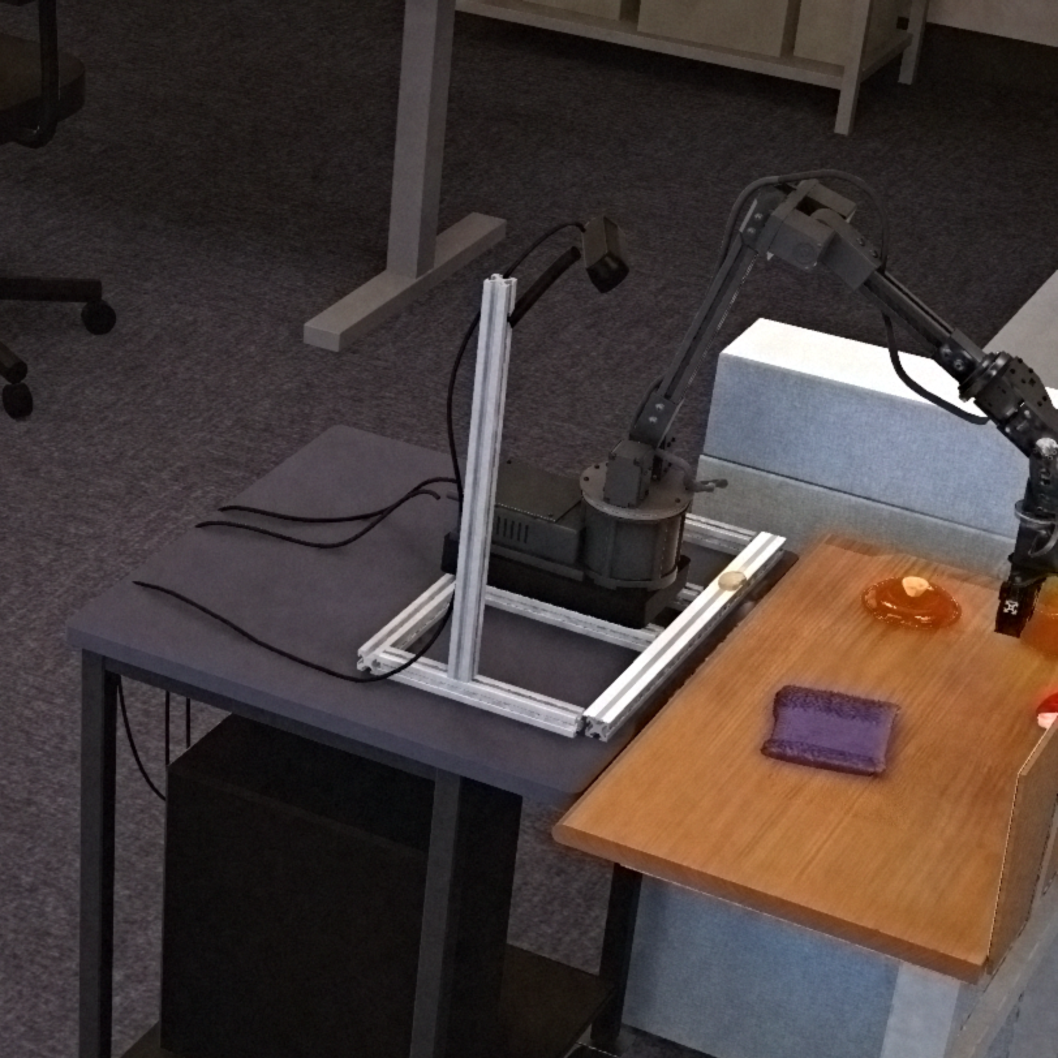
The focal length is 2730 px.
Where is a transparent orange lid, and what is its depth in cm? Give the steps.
Pixel: (917, 594)
Endpoints: (861, 603), (958, 603)
Size in the image = 958 − 861 = 97 px
True size ≈ 8.6 cm
Distance = focal length × true size / size in the image = 2730 × 8.6 / 97 = 242.0 cm
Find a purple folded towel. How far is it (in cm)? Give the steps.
Pixel: (816, 742)
Endpoints: (775, 718), (888, 743)
Size in the image = √((888 − 775)² + (743 − 718)²) = 116 px
True size ≈ 9.3 cm
Distance = focal length × true size / size in the image = 2730 × 9.3 / 116 = 218.9 cm
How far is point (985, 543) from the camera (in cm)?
258.0
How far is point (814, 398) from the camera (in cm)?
261.7
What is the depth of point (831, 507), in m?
2.646
